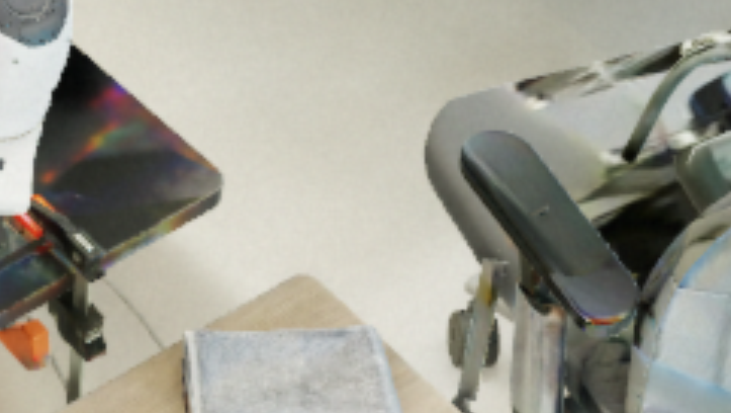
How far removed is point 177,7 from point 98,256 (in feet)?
4.615

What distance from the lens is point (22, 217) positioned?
9.548ft

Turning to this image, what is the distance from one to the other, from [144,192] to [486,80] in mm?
1293

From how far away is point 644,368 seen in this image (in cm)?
317.6

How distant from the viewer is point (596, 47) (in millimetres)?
4281

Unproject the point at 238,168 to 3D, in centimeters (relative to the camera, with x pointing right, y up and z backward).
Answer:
(-15.0, 4.5, -406.2)

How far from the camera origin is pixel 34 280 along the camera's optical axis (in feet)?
9.489

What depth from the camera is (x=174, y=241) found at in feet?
13.022

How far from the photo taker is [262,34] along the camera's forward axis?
13.856 ft

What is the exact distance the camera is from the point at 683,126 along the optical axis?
11.516 ft

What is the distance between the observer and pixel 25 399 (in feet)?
12.401

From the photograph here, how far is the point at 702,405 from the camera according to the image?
3199mm

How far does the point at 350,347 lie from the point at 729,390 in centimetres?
44.9

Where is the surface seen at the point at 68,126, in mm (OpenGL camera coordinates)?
(-260, 70, -3023)

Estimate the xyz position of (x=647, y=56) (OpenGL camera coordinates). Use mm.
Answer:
(292, 156, -3584)

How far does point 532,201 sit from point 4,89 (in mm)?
798
